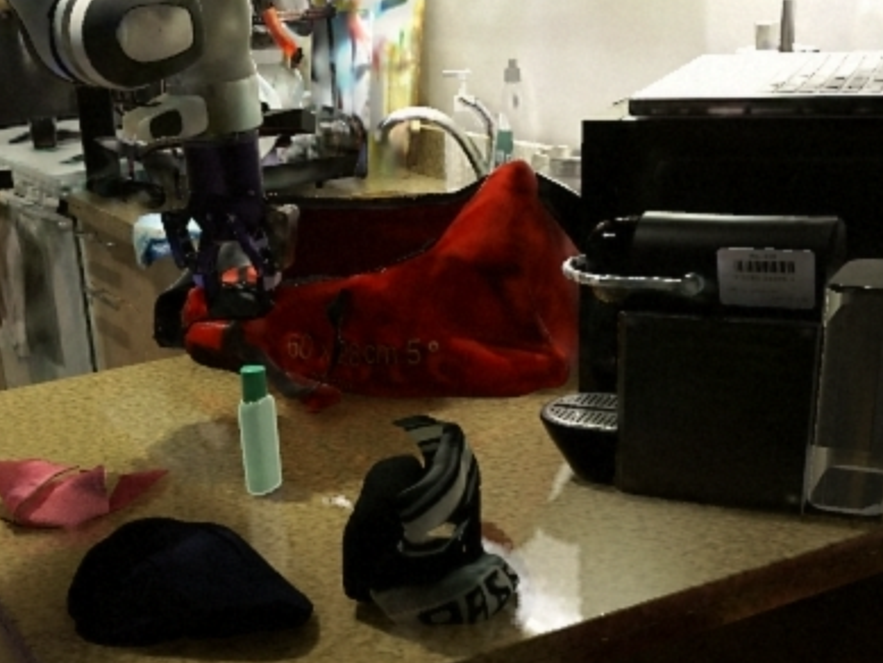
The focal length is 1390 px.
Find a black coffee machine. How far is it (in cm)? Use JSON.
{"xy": [779, 366], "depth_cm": 109.7}
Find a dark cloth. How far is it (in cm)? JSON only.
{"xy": [157, 598], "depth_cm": 99.3}
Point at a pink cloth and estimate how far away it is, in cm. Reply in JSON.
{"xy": [19, 487], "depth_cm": 123.9}
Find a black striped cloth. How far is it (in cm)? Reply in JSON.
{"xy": [407, 566], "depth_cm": 98.9}
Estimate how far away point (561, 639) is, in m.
0.997
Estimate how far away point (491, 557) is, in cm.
105.8
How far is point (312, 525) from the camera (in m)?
1.196
